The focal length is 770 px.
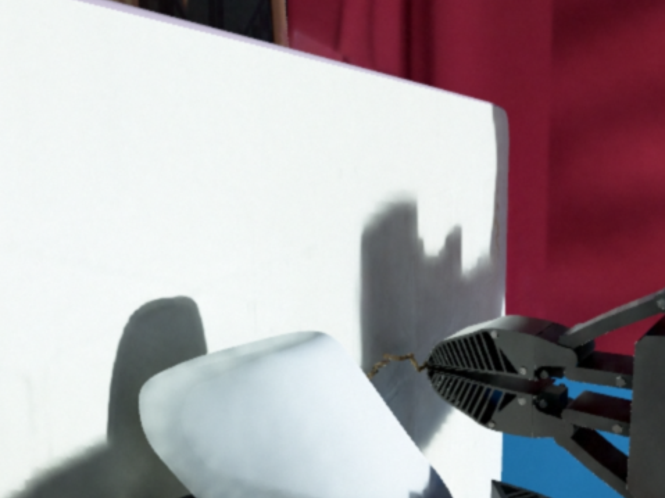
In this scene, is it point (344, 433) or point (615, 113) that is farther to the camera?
point (615, 113)

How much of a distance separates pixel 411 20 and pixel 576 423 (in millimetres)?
786

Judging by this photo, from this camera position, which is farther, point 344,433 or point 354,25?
point 354,25

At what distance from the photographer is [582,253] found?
3.277 ft

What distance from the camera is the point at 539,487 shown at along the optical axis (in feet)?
6.063

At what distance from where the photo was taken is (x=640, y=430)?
12.73 inches

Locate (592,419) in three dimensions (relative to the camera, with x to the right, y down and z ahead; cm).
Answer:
(11.8, 7.8, 34.8)

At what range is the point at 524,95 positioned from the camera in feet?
3.302

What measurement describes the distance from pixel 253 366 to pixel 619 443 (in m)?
1.785

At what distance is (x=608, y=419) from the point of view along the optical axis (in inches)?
13.52

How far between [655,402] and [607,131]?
714 mm

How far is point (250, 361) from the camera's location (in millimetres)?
167

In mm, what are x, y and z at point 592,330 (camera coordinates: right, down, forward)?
(117, 37, 345)

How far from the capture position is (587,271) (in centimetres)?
100.4

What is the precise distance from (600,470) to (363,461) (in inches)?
9.08

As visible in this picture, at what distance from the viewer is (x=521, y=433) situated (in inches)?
14.58

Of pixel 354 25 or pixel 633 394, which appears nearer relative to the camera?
pixel 633 394
